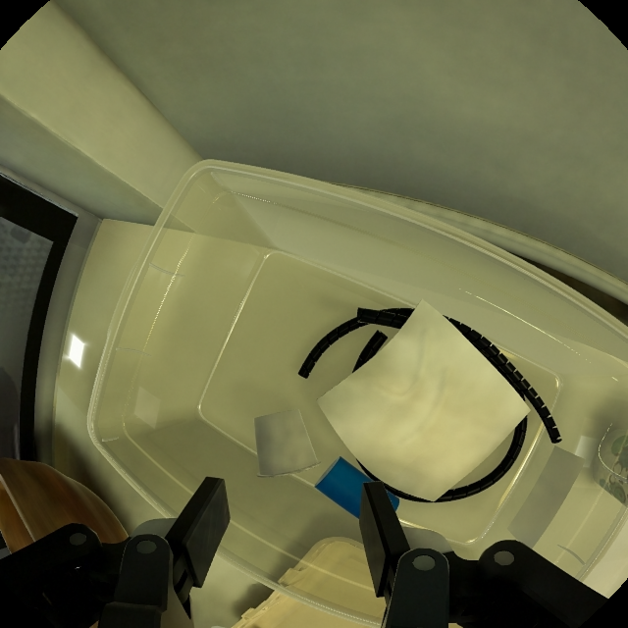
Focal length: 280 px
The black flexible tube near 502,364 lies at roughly 7.1 inches from the camera.
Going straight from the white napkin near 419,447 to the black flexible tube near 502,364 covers 3.5 inches.
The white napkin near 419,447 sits 7.4 inches from the camera.
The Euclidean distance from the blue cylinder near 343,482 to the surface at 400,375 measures 3.5 inches.
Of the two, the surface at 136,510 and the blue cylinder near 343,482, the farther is the surface at 136,510.
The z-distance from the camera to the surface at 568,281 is 13.3 inches.
